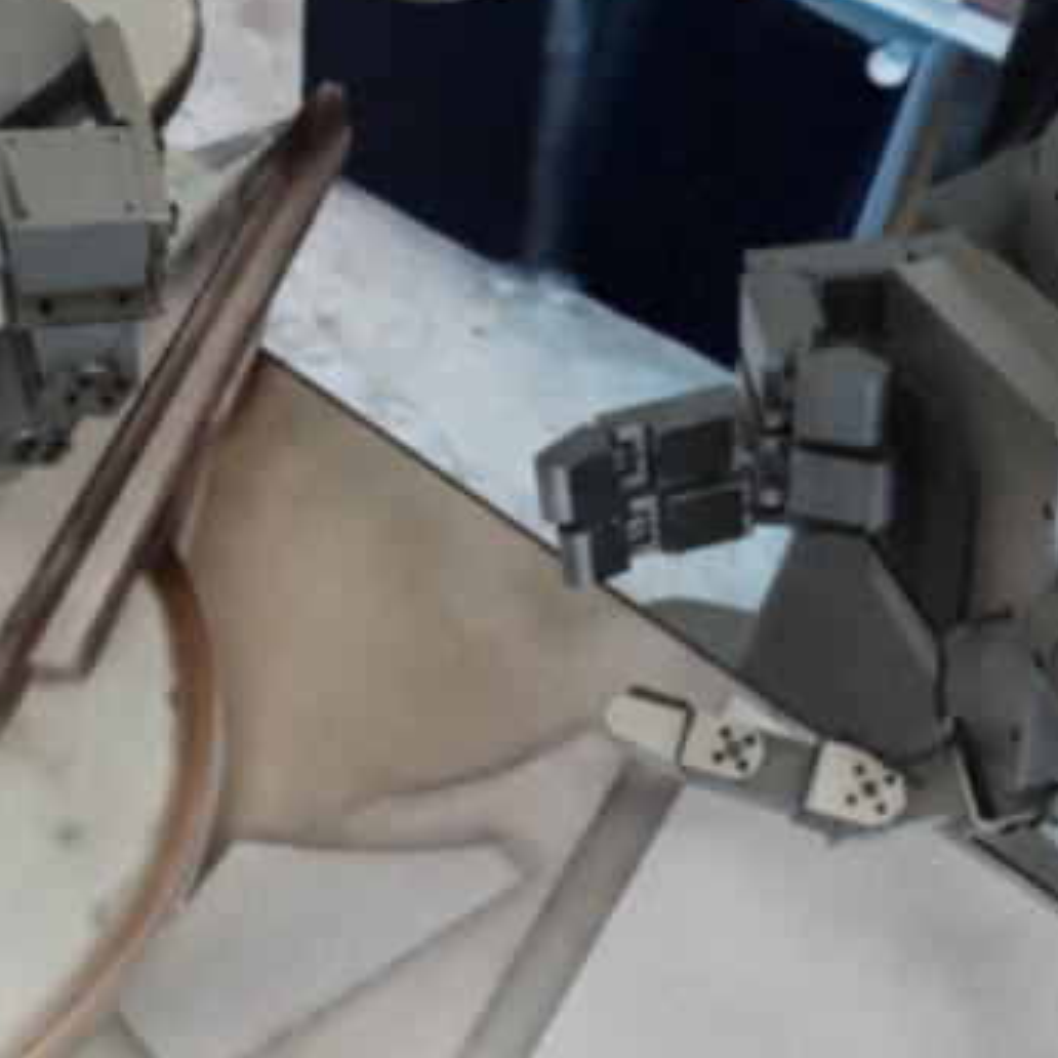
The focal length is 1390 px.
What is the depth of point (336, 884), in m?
0.524
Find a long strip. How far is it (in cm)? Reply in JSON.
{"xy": [207, 370], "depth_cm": 58.3}
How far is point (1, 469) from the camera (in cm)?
43.8
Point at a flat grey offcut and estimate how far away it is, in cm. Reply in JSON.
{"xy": [222, 988], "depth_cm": 49.5}
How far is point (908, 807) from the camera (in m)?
0.446
